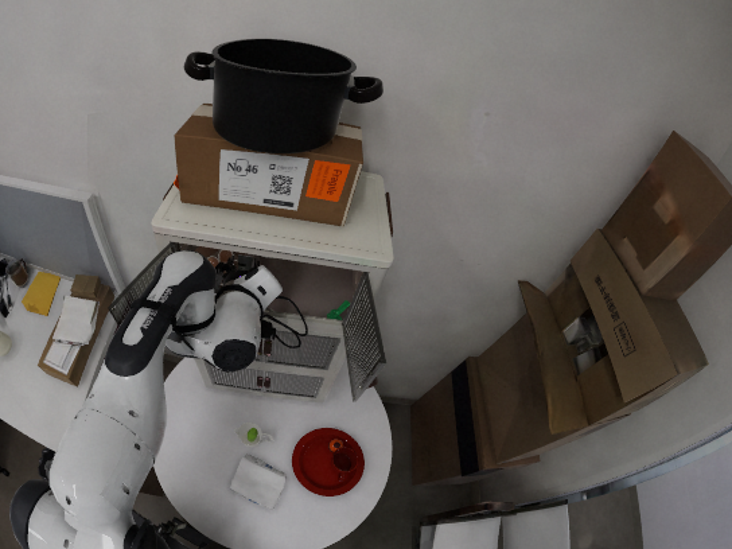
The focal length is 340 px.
For this image, determine the depth of the long carton near (80, 363). Give it in millimeters.
=> 928mm
Does the gap between the lens and the open carton near (661, 361) exceed 1000mm?
=> no
what is distance between the black cooking pot near (260, 113) and the long carton near (80, 363)
Give it in millimeters.
=> 1221mm
Distance of the cardboard box near (285, 186) from the lens, in millimeters?
=> 569mm
Who is nearer to the camera, the big carton near (437, 416) or the red plate near (315, 446)?
=> the red plate
Estimate depth: the black cooking pot near (260, 113). Give it in millimeters.
=> 428mm
Say the depth of pixel (678, 222). Give it in millimeters.
=> 586mm
